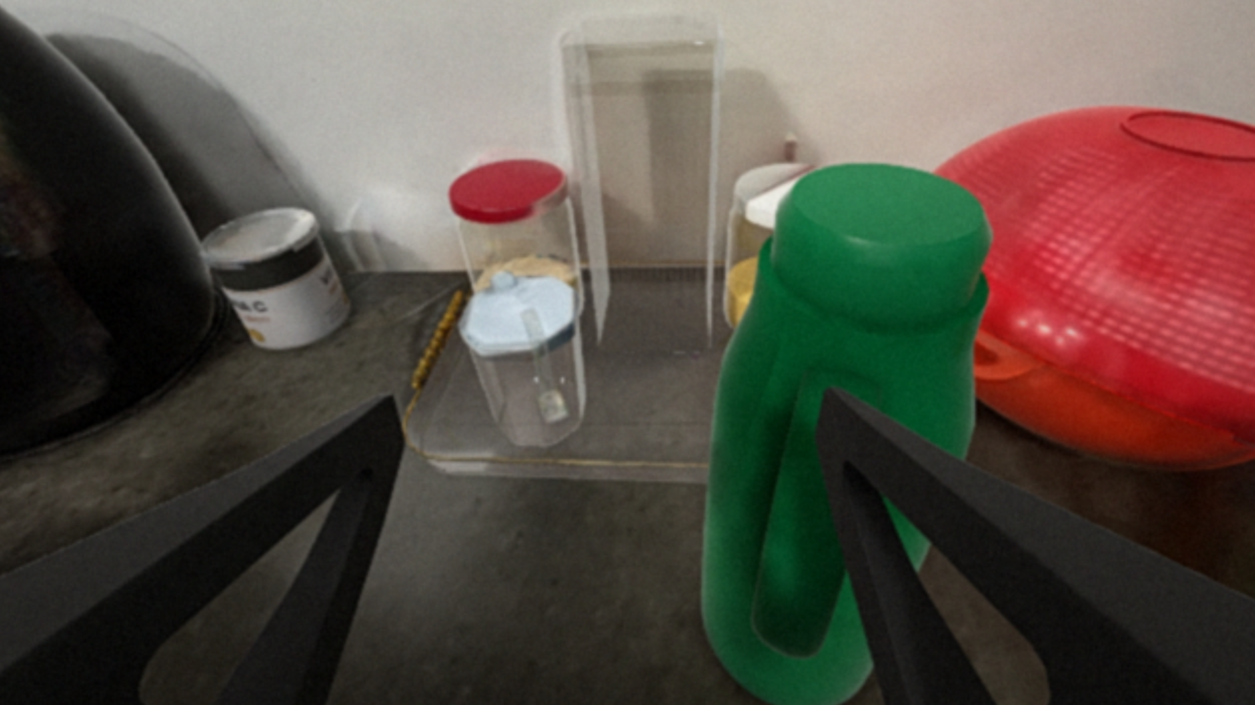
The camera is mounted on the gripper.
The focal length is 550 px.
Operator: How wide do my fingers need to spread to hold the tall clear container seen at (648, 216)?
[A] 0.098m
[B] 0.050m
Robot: A
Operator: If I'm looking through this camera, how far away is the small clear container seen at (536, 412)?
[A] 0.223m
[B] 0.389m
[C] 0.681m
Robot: B
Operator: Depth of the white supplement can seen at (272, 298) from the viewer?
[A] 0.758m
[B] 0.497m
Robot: B
